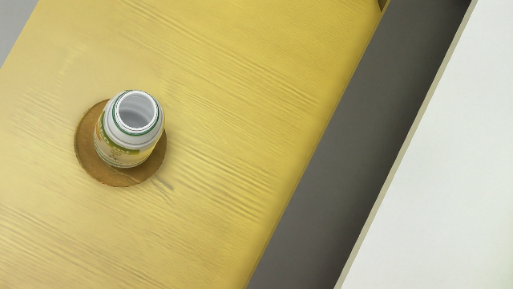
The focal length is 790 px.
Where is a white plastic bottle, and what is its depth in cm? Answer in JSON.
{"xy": [136, 120], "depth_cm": 85.5}
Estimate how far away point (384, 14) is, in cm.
80.3
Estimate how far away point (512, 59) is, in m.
0.605
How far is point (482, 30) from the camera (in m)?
0.603
